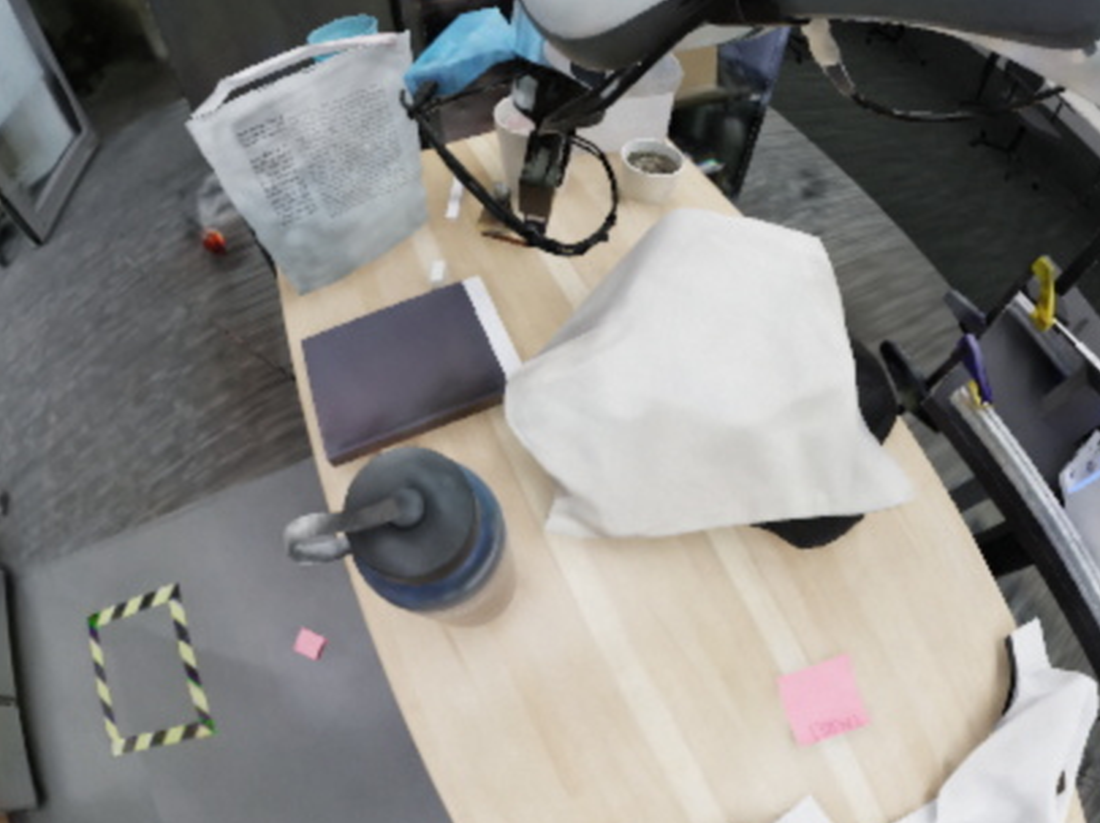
1. What's the distance from my viewpoint to the off-white cloth at (666, 351)?
38.2 centimeters.
2. The dark water bottle at (395, 533) vs the pouch at (330, 183), which is nearer the lens?
The dark water bottle.
3. Where along the depth axis is the dark flat box at (427, 349), counting from the camera?
52.3 centimeters.
4. Am I right that the dark flat box at (427, 349) is wider than 10 centimeters?
Yes.
